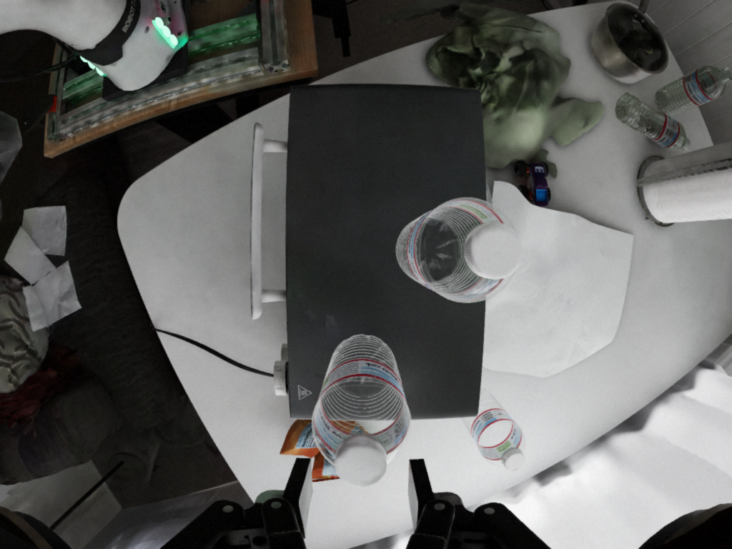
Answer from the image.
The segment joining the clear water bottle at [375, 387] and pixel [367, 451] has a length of 4.8 cm.
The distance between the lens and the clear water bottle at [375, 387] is 21.5 cm.
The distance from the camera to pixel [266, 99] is 127.8 cm.
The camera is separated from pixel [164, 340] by 57.7 cm.
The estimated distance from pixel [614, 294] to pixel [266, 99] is 128.6 cm.
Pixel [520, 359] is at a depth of 57.5 cm.
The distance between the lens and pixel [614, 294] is 56.3 cm.
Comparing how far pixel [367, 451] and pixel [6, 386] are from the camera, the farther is pixel [6, 386].
